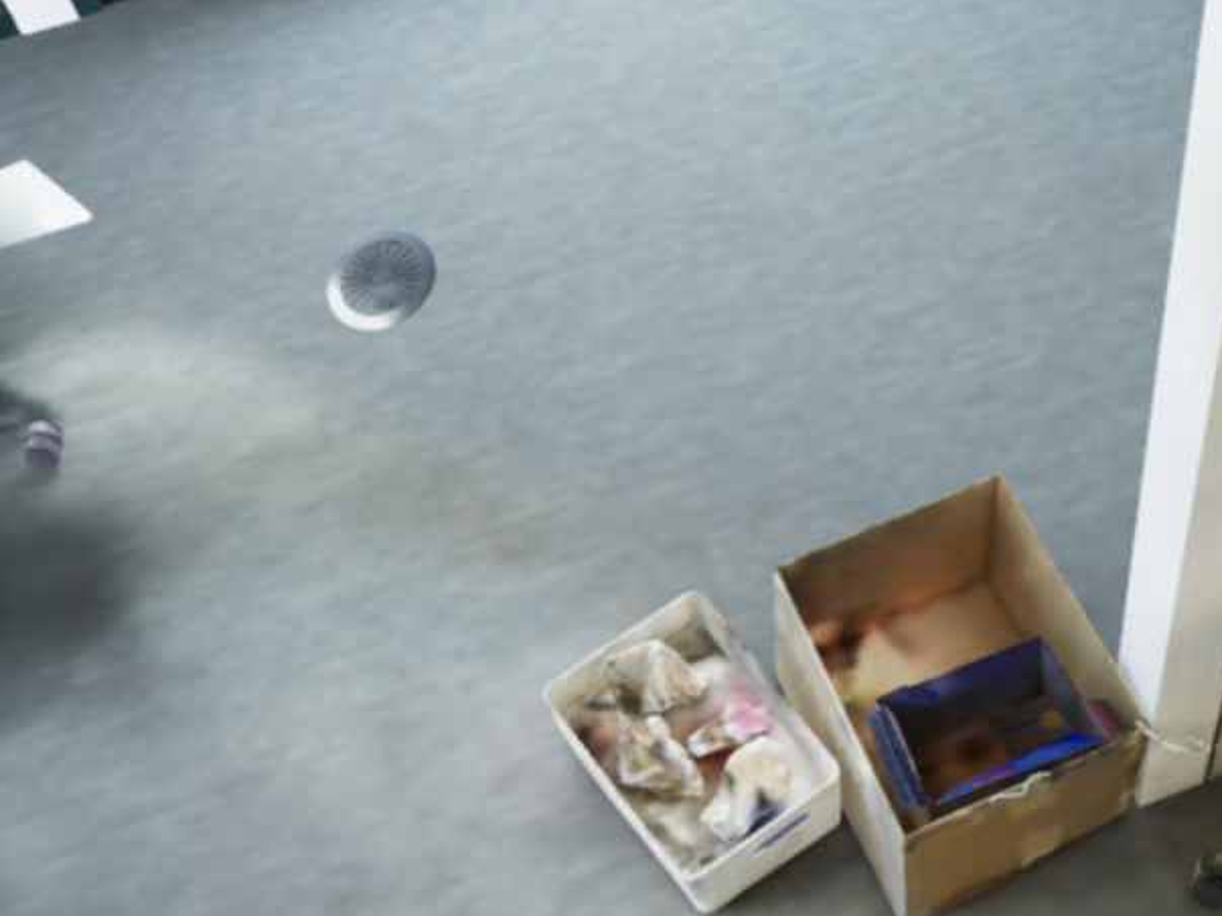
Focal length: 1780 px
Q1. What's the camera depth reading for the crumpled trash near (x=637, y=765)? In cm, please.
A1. 249

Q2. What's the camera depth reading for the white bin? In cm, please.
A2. 241

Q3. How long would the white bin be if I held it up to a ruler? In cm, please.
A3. 41

